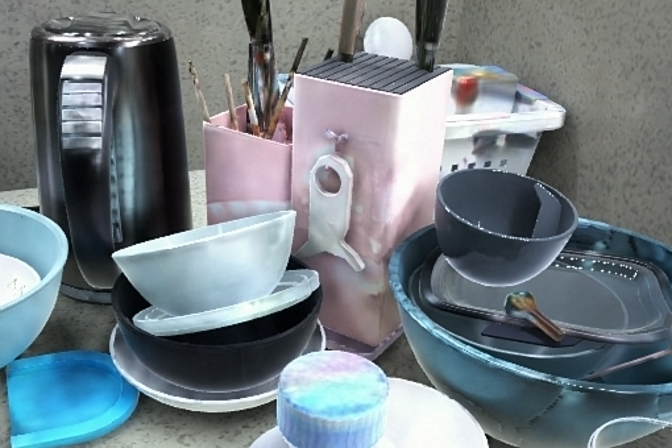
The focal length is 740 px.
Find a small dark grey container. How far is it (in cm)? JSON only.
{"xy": [497, 216], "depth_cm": 62.0}
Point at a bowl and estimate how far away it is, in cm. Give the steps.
Pixel: (239, 252)
Opposite edges: (133, 285), (290, 249)
Span in the image = sqrt((290 - 133)**2 + (285 - 249)**2) = 161 px
Real span ~ 12.4 cm
Depth = focal length * real span / span in the image = 740 * 12.4 / 161 = 57.0 cm
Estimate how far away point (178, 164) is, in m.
0.693
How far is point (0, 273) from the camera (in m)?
0.673
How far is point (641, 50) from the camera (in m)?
0.749
